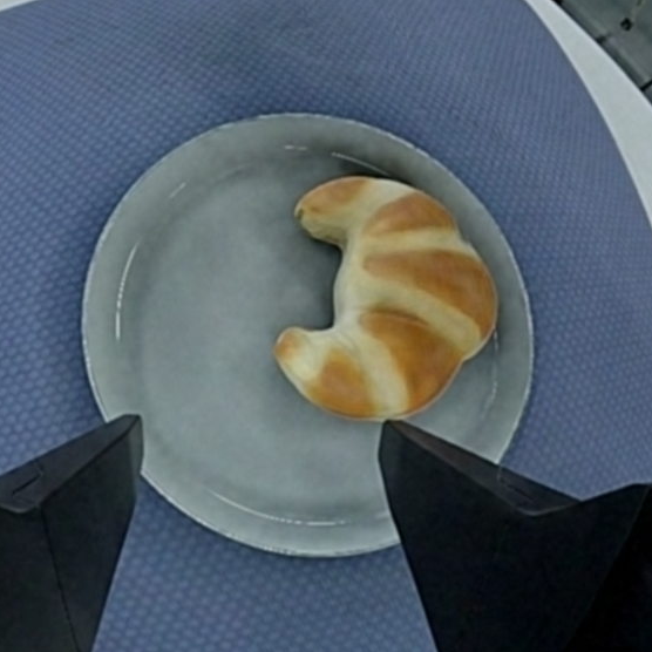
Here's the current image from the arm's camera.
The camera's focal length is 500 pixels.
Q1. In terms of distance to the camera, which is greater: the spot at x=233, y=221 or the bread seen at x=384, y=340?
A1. the spot at x=233, y=221

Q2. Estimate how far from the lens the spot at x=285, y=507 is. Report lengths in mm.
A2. 182 mm

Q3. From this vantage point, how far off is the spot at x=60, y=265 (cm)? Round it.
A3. 19 cm

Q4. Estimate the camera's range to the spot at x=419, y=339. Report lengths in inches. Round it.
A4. 7 in

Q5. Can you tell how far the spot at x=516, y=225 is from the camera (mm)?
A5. 244 mm

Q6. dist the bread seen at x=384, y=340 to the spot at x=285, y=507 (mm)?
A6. 74 mm

